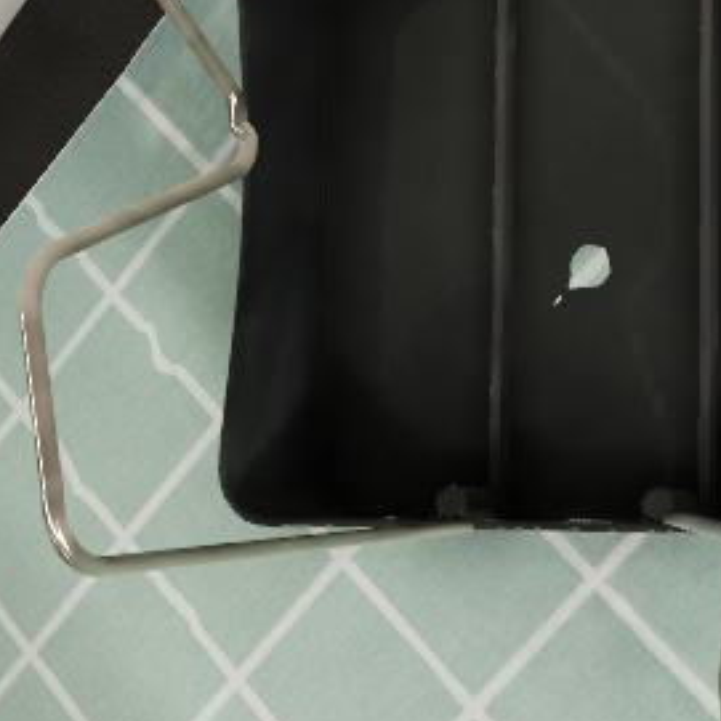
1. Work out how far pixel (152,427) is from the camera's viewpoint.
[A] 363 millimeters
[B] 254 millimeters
[A] 363 millimeters
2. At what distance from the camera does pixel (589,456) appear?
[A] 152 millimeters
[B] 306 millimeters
[B] 306 millimeters
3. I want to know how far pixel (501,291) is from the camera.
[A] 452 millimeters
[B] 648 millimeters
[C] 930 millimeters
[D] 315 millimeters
[D] 315 millimeters
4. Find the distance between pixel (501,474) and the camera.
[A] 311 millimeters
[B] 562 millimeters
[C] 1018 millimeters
[A] 311 millimeters
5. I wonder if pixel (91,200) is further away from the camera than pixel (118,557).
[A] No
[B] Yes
[B] Yes
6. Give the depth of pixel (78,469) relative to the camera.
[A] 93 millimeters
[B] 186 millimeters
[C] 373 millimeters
[C] 373 millimeters
